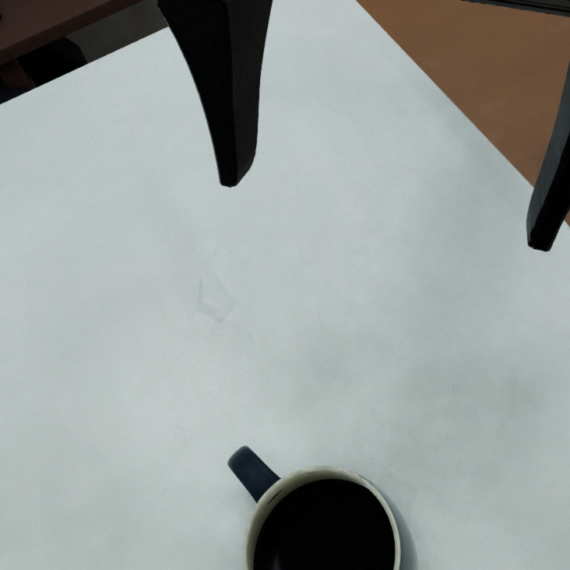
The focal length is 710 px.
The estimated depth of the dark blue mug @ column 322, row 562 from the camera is 0.391 m.
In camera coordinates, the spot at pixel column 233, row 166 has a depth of 0.238 m.
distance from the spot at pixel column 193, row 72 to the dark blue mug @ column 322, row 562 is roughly 0.276 m
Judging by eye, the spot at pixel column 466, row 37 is 1.619 m from the camera.
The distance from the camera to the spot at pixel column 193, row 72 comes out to 0.219 m.
